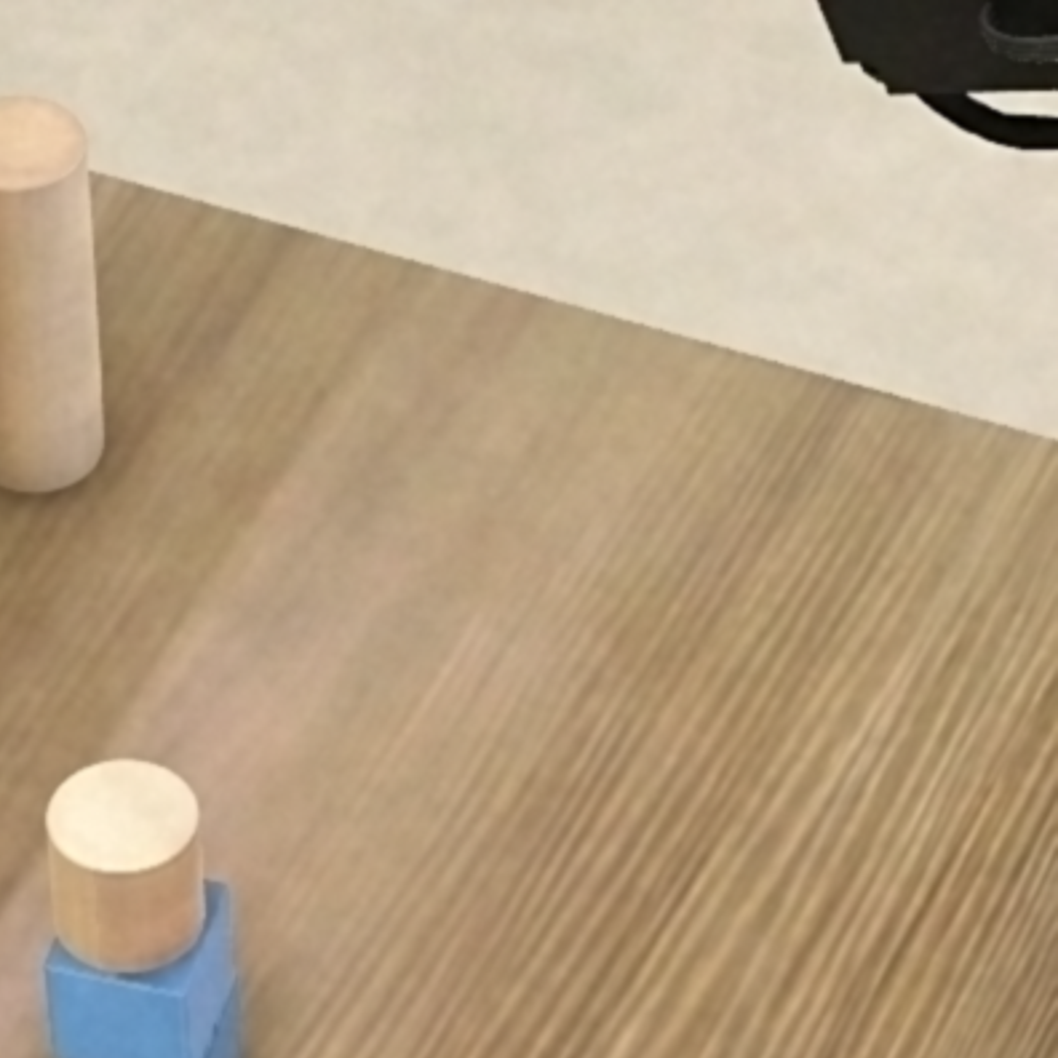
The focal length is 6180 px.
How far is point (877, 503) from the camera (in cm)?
131.8
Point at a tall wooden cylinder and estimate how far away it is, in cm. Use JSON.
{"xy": [44, 367], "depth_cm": 130.5}
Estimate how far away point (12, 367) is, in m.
1.305
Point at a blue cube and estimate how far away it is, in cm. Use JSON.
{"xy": [132, 1008], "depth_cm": 117.0}
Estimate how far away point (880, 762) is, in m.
1.267
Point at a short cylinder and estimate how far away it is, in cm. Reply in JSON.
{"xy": [132, 920], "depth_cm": 115.4}
